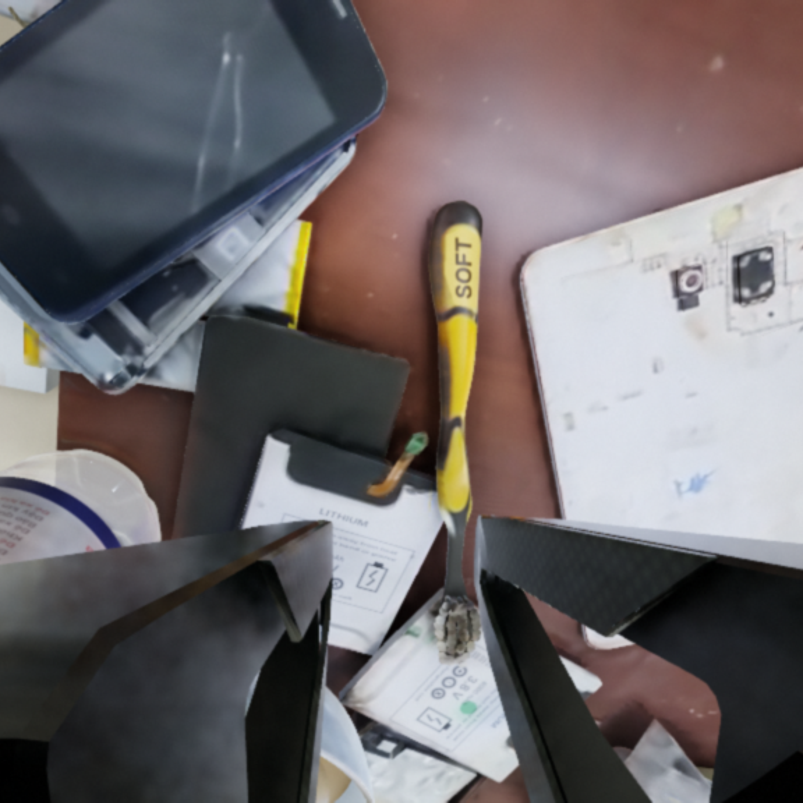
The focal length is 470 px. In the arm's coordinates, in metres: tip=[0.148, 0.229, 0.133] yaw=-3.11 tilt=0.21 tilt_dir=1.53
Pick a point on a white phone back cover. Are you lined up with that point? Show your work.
White phone back cover: pixel (668, 389)
Where the gripper would land: (385, 400)
Error right in the picture ≈ 0.103 m
Error up in the picture ≈ 0.003 m
Picture right, in the arm's axes = (cos(yaw), sin(yaw)) = (cos(-3.11), sin(-3.11)) = (-1.000, -0.032)
Picture up, in the arm's axes = (-sin(yaw), cos(yaw)) = (0.032, -1.000)
Move = error right * picture right + error up * picture up = 0.103 * (-1.000, -0.032) + 0.003 * (0.032, -1.000) = (-0.103, -0.006) m
New position = tip + move = (0.148, 0.229) + (-0.103, -0.006) = (0.045, 0.223) m
Length of the move = sqrt((-0.103)^2 + (-0.006)^2) = 0.103 m
Lined up (within 0.02 m)? 0.103 >= 0.02, so no
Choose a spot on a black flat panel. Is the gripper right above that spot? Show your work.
Black flat panel: pixel (240, 384)
Where the gripper would land: (385, 400)
Error right in the picture ≈ -0.051 m
Error up in the picture ≈ 0.007 m
Picture right, in the arm's axes = (cos(yaw), sin(yaw)) = (cos(-3.11), sin(-3.11)) = (-1.000, -0.032)
Picture up, in the arm's axes = (-sin(yaw), cos(yaw)) = (0.032, -1.000)
Move = error right * picture right + error up * picture up = -0.051 * (-1.000, -0.032) + 0.007 * (0.032, -1.000) = (0.051, -0.005) m
New position = tip + move = (0.148, 0.229) + (0.051, -0.005) = (0.199, 0.224) m
Length of the move = sqrt(0.051^2 + (-0.005)^2) = 0.051 m
Lined up (within 0.02 m)? 0.051 >= 0.02, so no
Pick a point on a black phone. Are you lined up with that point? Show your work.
Black phone: pixel (180, 102)
Where the gripper would land: (385, 400)
Error right in the picture ≈ -0.054 m
Error up in the picture ≈ 0.088 m
Picture right, in the arm's axes = (cos(yaw), sin(yaw)) = (cos(-3.11), sin(-3.11)) = (-1.000, -0.032)
Picture up, in the arm's axes = (-sin(yaw), cos(yaw)) = (0.032, -1.000)
Move = error right * picture right + error up * picture up = -0.054 * (-1.000, -0.032) + 0.088 * (0.032, -1.000) = (0.057, -0.086) m
New position = tip + move = (0.148, 0.229) + (0.057, -0.086) = (0.205, 0.143) m
Length of the move = sqrt(0.057^2 + (-0.086)^2) = 0.103 m
Lined up (within 0.02 m)? 0.103 >= 0.02, so no
